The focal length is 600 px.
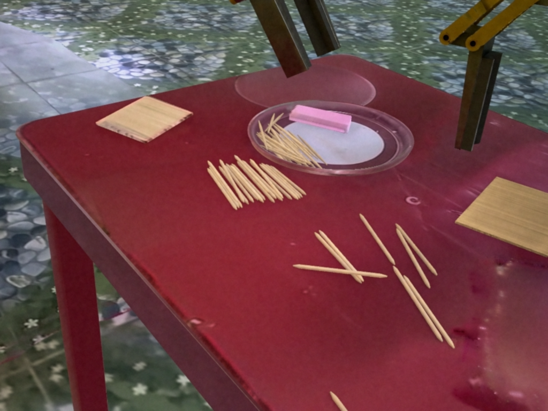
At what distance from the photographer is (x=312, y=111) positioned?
575 mm

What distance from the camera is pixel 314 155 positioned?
51.5 centimetres

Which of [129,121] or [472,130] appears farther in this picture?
[129,121]

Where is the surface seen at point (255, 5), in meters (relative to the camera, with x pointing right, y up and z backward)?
(-0.016, 0.165, -0.499)

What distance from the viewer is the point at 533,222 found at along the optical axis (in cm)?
44.3

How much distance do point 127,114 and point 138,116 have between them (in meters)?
0.013

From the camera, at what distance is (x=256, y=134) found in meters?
0.548

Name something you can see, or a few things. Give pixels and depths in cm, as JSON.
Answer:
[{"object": "loose tan stick", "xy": [431, 324], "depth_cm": 34.8}, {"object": "flat tan wooden panel", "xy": [514, 201], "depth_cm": 46.8}, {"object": "pink eraser", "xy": [300, 112], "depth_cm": 57.2}, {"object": "small square tan panel", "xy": [128, 121], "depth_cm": 55.8}]

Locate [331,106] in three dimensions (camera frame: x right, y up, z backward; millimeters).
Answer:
(58, 99, -606)

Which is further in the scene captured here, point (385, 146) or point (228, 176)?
point (385, 146)

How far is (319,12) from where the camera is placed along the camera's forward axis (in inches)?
21.64

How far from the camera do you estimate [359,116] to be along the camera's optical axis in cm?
59.4

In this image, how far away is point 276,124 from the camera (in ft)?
1.852

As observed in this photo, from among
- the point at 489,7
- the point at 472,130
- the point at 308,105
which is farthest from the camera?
the point at 308,105

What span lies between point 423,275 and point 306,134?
8.39 inches

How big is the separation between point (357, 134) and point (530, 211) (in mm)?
170

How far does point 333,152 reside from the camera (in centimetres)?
52.7

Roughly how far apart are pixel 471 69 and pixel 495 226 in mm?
114
